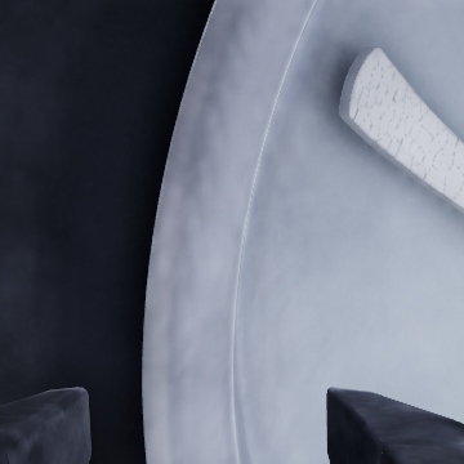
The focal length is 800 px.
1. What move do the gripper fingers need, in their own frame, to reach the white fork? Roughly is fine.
3cm right / 4cm up / 5cm forward.
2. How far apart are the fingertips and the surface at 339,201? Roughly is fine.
7cm.
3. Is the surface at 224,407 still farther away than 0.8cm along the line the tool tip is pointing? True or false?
True.
